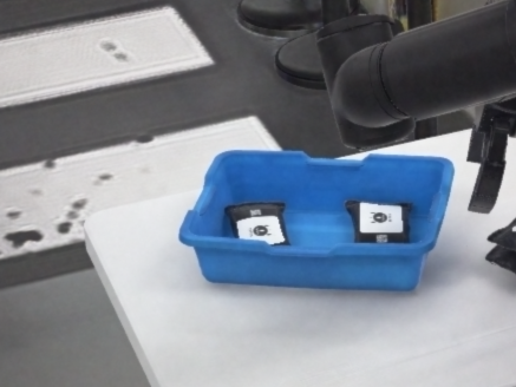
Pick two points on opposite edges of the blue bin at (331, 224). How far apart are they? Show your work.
Actual span ≈ 32.1 cm
Edge pixels: (185, 216), (441, 224)
Span in the image = √((441 − 185)² + (224 − 216)²) = 256 px
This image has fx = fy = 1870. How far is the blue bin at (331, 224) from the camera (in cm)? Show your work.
Depth = focal length × actual span / span in the image = 1870 × 32.1 / 256 = 234.5 cm
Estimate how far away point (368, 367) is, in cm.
215.2
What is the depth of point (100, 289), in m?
3.786
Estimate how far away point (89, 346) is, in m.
3.603
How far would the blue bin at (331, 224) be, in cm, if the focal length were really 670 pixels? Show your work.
Depth = focal length × actual span / span in the image = 670 × 32.1 / 256 = 84.0 cm
